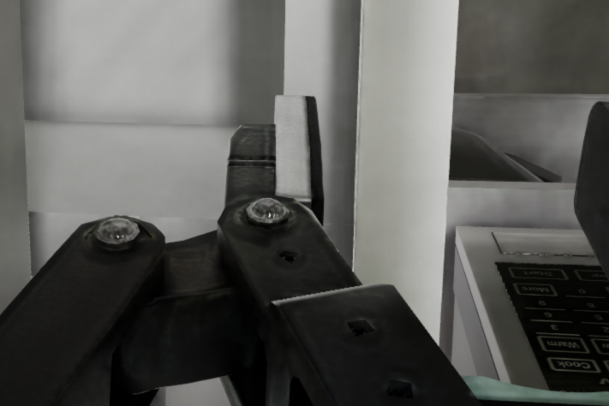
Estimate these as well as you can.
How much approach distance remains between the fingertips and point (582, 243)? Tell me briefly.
Approx. 32.4 cm.
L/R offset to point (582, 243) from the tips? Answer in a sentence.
It comes to 15.4 cm right.
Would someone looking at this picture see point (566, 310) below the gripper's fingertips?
Yes.
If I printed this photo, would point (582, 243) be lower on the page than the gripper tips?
Yes.
